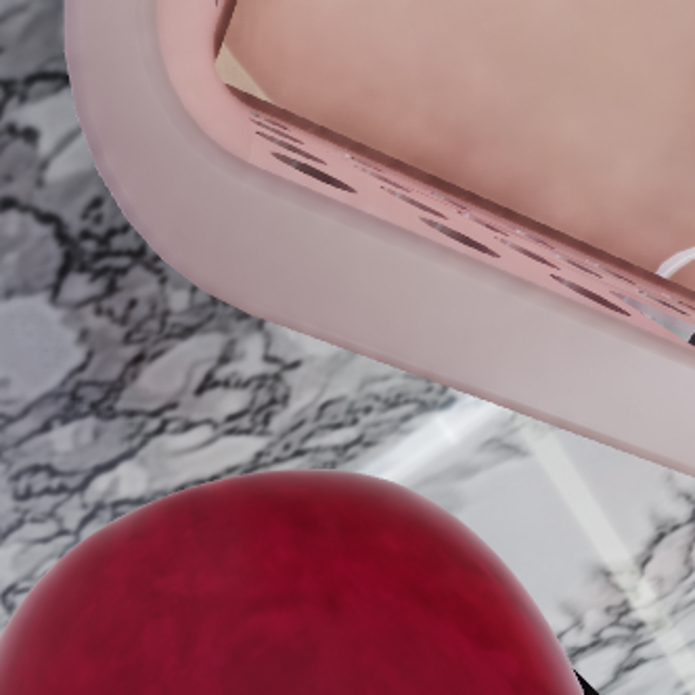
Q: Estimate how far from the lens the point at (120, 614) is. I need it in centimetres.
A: Somewhere near 6.3 cm.
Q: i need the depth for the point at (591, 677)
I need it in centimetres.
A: Its depth is about 20.3 cm.
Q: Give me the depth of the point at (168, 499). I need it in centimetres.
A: Maybe 7.7 cm.
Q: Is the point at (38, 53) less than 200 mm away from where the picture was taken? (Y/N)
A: Y
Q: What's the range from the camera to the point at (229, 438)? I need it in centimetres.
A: It's about 15.3 cm away.
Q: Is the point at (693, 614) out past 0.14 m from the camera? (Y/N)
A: Y
